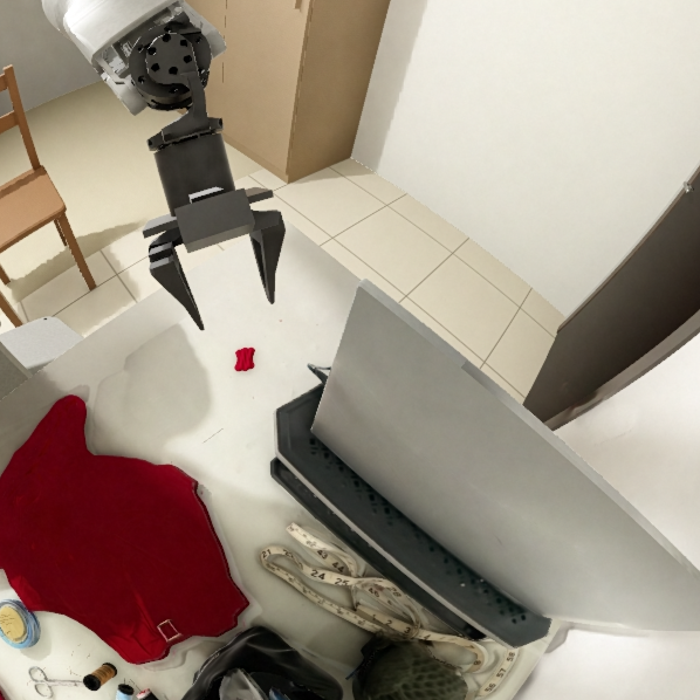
### Which is the more faraway one, the cream measuring tape at (347, 572) or the clear plastic packet at (239, 694)?
cream measuring tape

### Estimate the distance between the camera and the red garment at (135, 534). Give it in centimeters. Roughly is fine.
33

### What distance is the black laptop cooling stand at (356, 514) from the camera at in centimeters? Roughly is fine.
34

### Depth to the grey open laptop at (543, 550), please. Give it in centimeters. Roughly is fine.
20

### Is distance camera to the spot at pixel (409, 146) smaller than 420 cm? Yes or no?
Yes.

